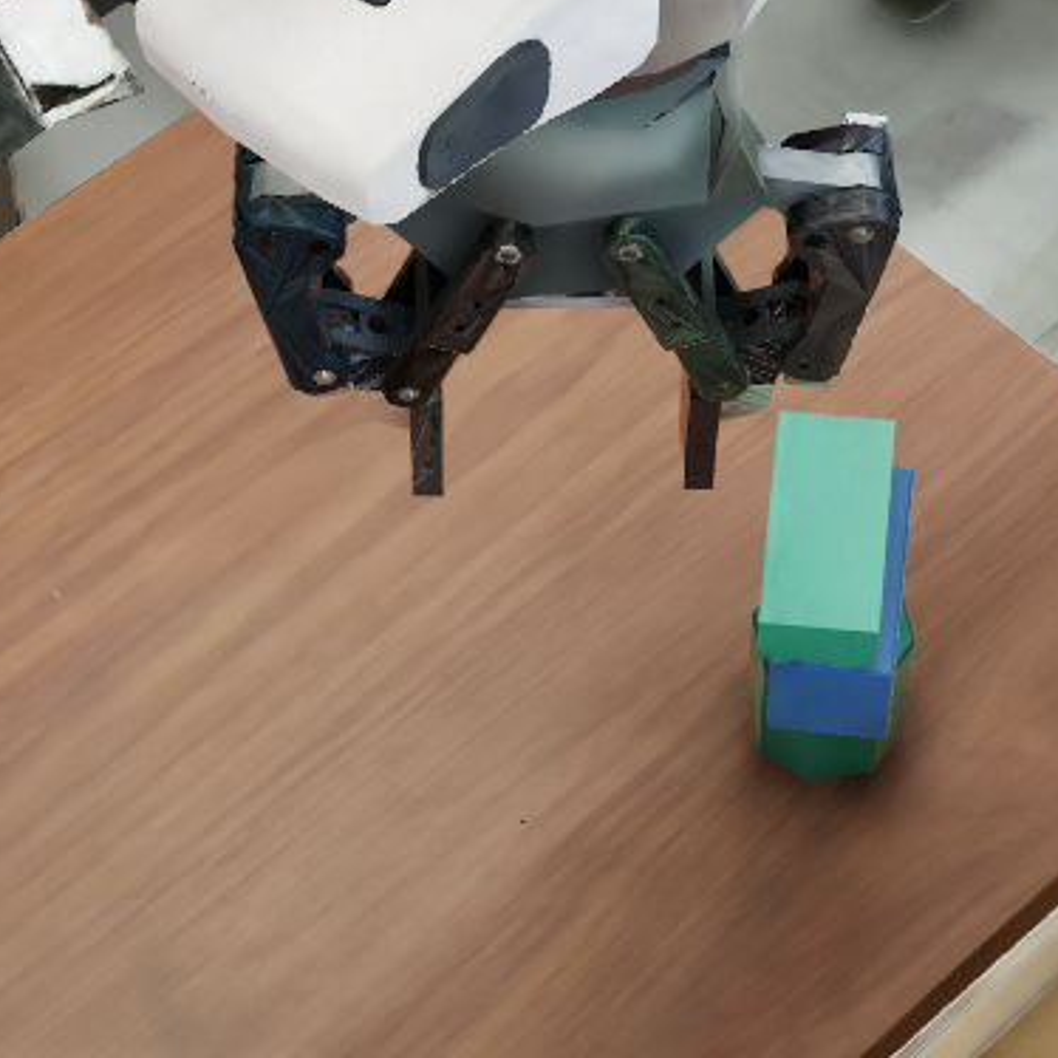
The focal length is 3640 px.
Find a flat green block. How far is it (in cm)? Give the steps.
Pixel: (838, 550)
Edge pixels: (767, 534), (884, 543)
Size in pixels = sqrt((884 - 767)**2 + (543 - 534)**2) = 117 px
Physical size ~ 2.7 cm
Distance from the camera = focal length * physical size / size in pixels = 3640 * 2.7 / 117 = 84.0 cm
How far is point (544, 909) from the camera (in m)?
0.879
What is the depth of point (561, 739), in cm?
90.8
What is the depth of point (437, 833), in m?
0.892
